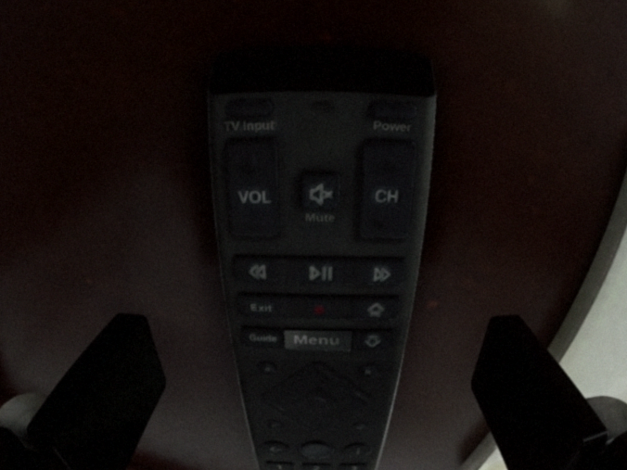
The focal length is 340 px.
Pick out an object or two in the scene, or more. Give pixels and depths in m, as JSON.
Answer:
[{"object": "dark grey remote control", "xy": [359, 127], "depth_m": 0.058}]

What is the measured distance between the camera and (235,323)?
76mm

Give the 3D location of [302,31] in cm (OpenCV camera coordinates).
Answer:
(-0.2, -4.4, 6.4)

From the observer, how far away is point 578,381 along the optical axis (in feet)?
0.348

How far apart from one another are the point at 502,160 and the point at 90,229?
11.5 cm

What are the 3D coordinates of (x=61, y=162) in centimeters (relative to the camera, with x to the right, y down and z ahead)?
(-7.1, -2.1, 7.7)

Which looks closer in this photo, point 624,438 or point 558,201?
point 624,438

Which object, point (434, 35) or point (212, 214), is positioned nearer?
point (434, 35)

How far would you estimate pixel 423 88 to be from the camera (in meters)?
0.056

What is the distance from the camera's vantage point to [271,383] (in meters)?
0.084

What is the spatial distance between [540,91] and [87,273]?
141mm

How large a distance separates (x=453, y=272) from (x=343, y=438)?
62mm

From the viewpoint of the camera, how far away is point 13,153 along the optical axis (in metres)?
0.075

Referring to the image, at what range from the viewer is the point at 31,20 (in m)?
0.058

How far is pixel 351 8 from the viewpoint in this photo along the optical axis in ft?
0.202

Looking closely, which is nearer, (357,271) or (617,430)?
(617,430)

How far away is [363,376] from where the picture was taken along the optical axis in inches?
3.22

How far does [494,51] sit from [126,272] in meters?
0.116
